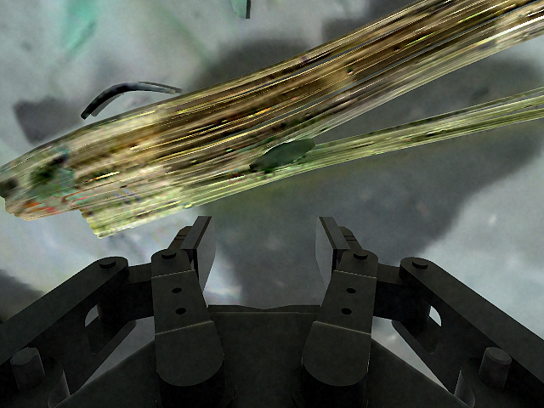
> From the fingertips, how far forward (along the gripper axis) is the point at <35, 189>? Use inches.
3.1
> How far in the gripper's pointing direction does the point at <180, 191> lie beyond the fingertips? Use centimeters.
9.0
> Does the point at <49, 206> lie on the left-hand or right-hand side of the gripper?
left
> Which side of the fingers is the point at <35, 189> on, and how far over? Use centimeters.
16.1 left
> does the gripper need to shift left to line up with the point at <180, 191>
yes
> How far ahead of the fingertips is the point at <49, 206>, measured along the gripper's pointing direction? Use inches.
3.1
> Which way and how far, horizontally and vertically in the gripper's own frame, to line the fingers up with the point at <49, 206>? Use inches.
6.1 left, 0.5 down
